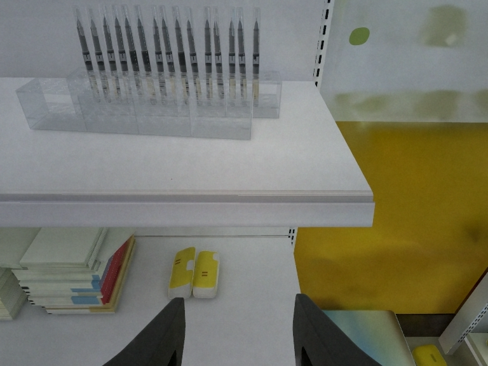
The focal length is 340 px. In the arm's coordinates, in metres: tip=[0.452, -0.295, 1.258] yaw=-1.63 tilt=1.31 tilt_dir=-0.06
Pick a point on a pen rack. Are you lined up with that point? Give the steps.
Pen rack: at (103, 124)
Going straight down, the gripper lands: below the picture
Offset right in the picture ≈ -0.192 m
Offset up in the picture ≈ 0.368 m
Picture right, in the arm's axes = (cos(yaw), sin(yaw)) = (cos(-1.63), sin(-1.63)) = (-0.059, -0.998)
Picture up, in the arm's axes = (-sin(yaw), cos(yaw)) = (0.998, -0.059)
Move = offset right × picture right + offset up × picture up = -0.192 × (-0.059, -0.998) + 0.368 × (0.998, -0.059) = (0.379, 0.170) m
New position = tip + move = (0.452, -0.295) + (0.379, 0.170) = (0.831, -0.125) m
Length of the move = √(0.379² + 0.170²) = 0.415 m
Lined up (within 0.02 m)? 0.415 ≥ 0.02, so no
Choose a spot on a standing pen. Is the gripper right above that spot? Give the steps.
Standing pen: at (208, 33)
Going straight down, the gripper lands: below the picture
Offset right in the picture ≈ -0.047 m
Offset up in the picture ≈ 0.445 m
Picture right, in the arm's axes = (cos(yaw), sin(yaw)) = (cos(-1.63), sin(-1.63)) = (-0.059, -0.998)
Picture up, in the arm's axes = (-sin(yaw), cos(yaw)) = (0.998, -0.059)
Move = offset right × picture right + offset up × picture up = -0.047 × (-0.059, -0.998) + 0.445 × (0.998, -0.059) = (0.447, 0.021) m
New position = tip + move = (0.452, -0.295) + (0.447, 0.021) = (0.899, -0.274) m
Length of the move = √(0.447² + 0.021²) = 0.447 m
Lined up (within 0.02 m)? 0.447 ≥ 0.02, so no
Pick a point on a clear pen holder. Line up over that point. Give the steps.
Clear pen holder: at (270, 111)
Going straight down, the gripper lands: below the picture
Offset right in the picture ≈ 0.045 m
Offset up in the picture ≈ 0.422 m
Picture right, in the arm's axes = (cos(yaw), sin(yaw)) = (cos(-1.63), sin(-1.63)) = (-0.059, -0.998)
Picture up, in the arm's axes = (-sin(yaw), cos(yaw)) = (0.998, -0.059)
Move = offset right × picture right + offset up × picture up = 0.045 × (-0.059, -0.998) + 0.422 × (0.998, -0.059) = (0.419, -0.070) m
New position = tip + move = (0.452, -0.295) + (0.419, -0.070) = (0.871, -0.365) m
Length of the move = √(0.419² + (-0.070)²) = 0.425 m
Already lined up (within 0.02 m)? 0.425 ≥ 0.02, so no
